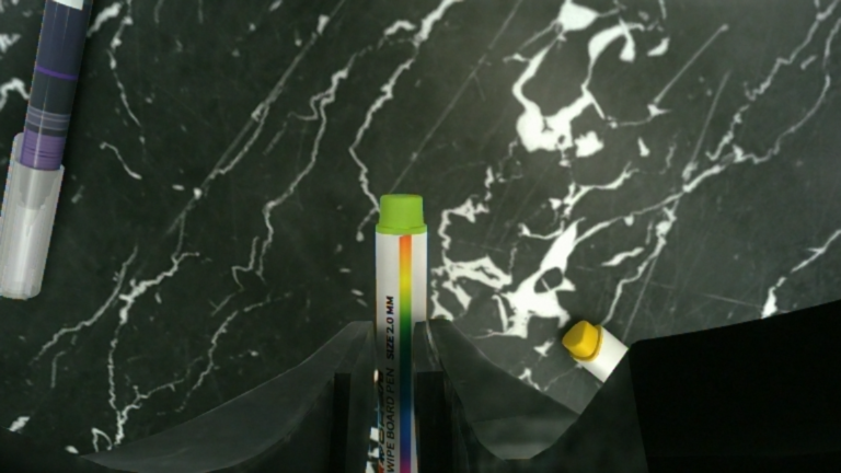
Prompt: Measure the gap from the fingertips to the purple pen at (48, 105).
Response: 10.6 centimeters

